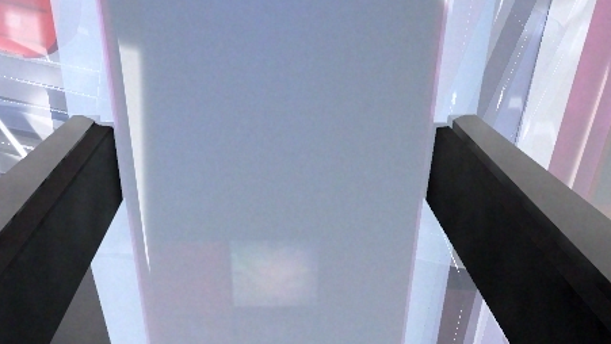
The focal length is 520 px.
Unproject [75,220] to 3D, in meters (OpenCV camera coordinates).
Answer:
(-0.027, 0.006, 0.058)

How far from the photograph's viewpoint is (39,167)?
0.194 ft

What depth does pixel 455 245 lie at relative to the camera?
7.0 centimetres

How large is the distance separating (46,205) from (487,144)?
0.178 ft

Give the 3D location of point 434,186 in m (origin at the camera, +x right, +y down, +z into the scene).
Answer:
(0.019, 0.002, 0.078)

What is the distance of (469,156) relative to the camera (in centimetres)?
6.8

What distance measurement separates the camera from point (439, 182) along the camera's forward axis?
76 millimetres

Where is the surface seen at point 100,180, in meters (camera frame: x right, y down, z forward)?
(-0.028, 0.001, 0.067)

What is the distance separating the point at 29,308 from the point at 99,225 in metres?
0.02

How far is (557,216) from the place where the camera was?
2.10 inches

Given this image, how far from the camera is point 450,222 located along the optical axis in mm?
71

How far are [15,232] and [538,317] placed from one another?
49 millimetres

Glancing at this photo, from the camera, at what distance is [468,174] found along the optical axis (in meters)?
0.07

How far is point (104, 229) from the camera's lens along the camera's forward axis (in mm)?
69

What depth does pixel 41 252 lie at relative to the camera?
1.92 inches

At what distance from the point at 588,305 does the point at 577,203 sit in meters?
0.02
